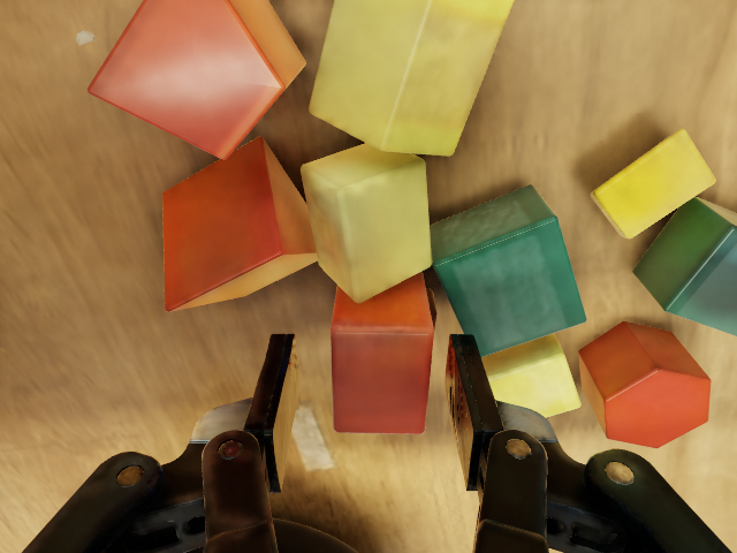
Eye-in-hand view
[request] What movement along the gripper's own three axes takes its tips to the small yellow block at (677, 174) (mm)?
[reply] Right by 86 millimetres / up by 50 millimetres / forward by 19 millimetres
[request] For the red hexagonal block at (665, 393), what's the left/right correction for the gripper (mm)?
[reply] Right by 100 millimetres
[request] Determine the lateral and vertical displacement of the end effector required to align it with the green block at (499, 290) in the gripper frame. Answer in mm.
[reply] Right by 39 millimetres / up by 16 millimetres
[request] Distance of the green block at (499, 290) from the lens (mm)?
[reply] Roughly 154 millimetres
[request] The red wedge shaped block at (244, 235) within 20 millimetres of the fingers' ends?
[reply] No
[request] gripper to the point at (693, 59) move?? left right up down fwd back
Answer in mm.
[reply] Right by 92 millimetres / up by 78 millimetres / forward by 38 millimetres
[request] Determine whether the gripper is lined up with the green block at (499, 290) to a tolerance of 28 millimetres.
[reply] No
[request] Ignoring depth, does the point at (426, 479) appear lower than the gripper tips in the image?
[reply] Yes
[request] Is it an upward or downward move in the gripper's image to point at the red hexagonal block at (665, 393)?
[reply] Down
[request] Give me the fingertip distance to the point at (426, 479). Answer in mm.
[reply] Roughly 118 millimetres
